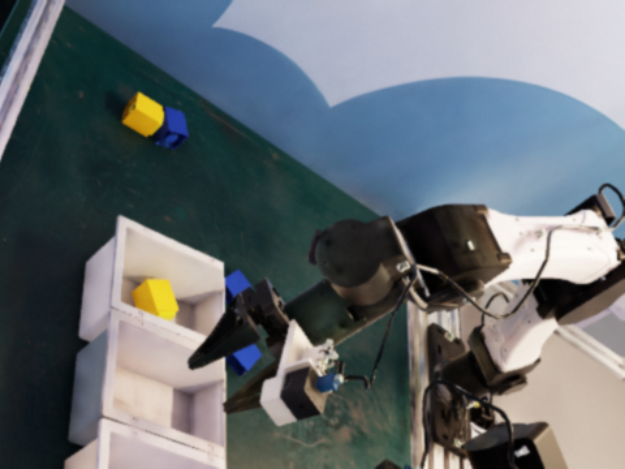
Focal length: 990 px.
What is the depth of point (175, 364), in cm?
104.2
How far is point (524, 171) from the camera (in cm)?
150.8
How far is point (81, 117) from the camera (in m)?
1.223
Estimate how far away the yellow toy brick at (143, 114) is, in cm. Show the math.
True span ≈ 4.4 cm
Edge pixels: (134, 130), (152, 100)
Apparent span = sqrt((152 - 134)^2 + (130 - 100)^2) = 35 px
Depth = focal length * true span / apparent span = 990 * 4.4 / 35 = 124.5 cm
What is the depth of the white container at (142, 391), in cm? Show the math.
True span ≈ 16.5 cm
Edge pixels: (75, 373), (225, 397)
Apparent span = sqrt((225 - 75)^2 + (397 - 373)^2) = 152 px
Depth = focal length * true span / apparent span = 990 * 16.5 / 152 = 107.5 cm
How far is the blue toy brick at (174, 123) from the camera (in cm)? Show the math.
True span ≈ 5.0 cm
Edge pixels: (166, 147), (179, 110)
Apparent span = sqrt((179 - 166)^2 + (147 - 110)^2) = 39 px
Depth = focal length * true span / apparent span = 990 * 5.0 / 39 = 126.9 cm
